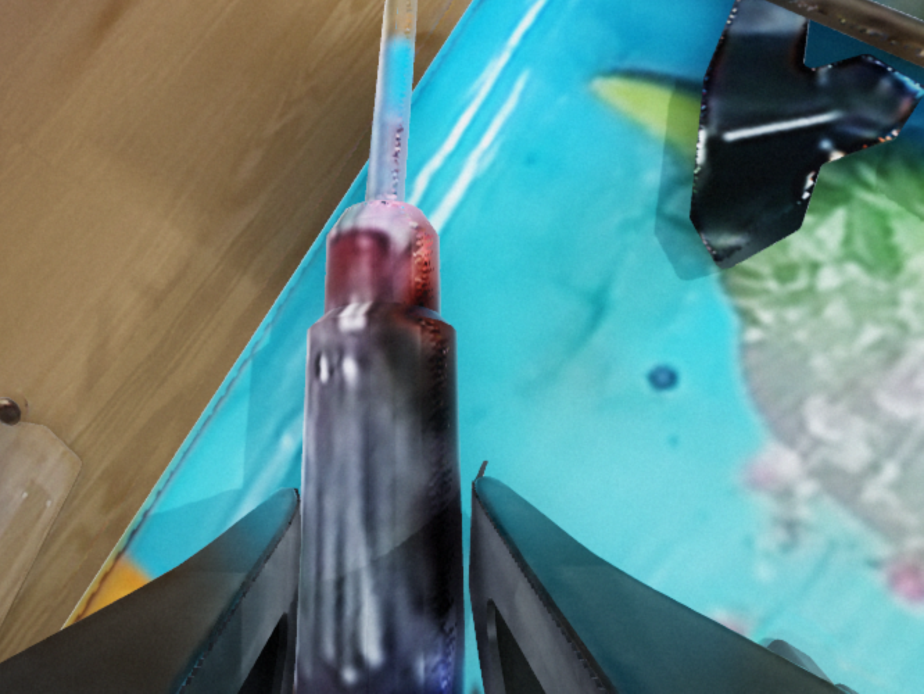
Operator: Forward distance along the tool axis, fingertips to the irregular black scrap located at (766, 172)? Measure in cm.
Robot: 2.4 cm.
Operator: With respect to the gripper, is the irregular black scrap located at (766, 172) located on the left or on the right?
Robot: Right.
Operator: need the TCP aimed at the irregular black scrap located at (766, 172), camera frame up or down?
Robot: Up.
